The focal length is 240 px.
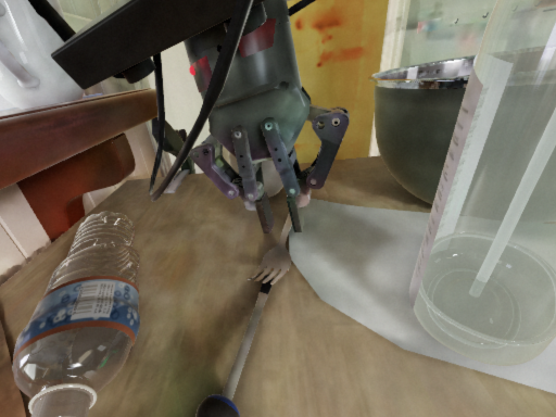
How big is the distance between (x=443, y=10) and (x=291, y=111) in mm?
1693

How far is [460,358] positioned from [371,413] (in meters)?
0.064

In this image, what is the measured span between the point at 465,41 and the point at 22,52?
1.870 metres

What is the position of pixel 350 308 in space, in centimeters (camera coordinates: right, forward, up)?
(4.6, 19.1, -7.3)

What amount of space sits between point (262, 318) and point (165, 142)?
0.313m

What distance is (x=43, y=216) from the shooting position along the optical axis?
294 mm

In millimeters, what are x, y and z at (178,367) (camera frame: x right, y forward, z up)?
(-68, 148, -104)

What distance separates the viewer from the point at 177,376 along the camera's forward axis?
0.144 metres

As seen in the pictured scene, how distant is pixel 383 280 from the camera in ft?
0.709

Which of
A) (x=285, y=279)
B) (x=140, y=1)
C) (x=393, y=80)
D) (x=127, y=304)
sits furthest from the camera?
(x=393, y=80)

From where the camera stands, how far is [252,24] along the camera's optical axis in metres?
0.098

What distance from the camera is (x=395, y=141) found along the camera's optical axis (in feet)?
0.889

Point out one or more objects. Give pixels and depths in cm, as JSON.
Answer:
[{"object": "fork", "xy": [277, 263], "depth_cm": 22.9}]

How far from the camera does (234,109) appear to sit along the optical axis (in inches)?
7.33

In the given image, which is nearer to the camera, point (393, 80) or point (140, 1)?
point (140, 1)

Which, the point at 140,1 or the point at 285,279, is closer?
the point at 140,1

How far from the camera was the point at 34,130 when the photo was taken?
143 millimetres

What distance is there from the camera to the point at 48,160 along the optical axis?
0.153 m
